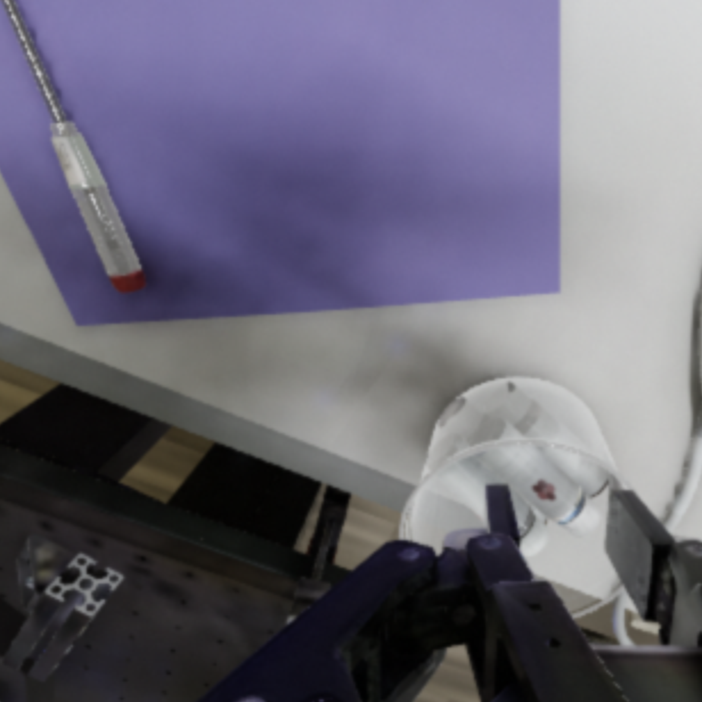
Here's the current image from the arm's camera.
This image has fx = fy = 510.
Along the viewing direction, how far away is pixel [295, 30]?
227 millimeters

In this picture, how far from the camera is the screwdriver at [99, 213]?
269 millimeters

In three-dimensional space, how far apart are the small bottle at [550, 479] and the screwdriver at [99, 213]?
245 millimeters

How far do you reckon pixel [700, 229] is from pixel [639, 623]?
1284 millimeters

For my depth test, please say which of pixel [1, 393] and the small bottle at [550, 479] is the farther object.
pixel [1, 393]

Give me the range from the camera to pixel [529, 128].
214 millimeters

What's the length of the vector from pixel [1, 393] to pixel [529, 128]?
1480 millimeters

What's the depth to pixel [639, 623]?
1088 millimeters

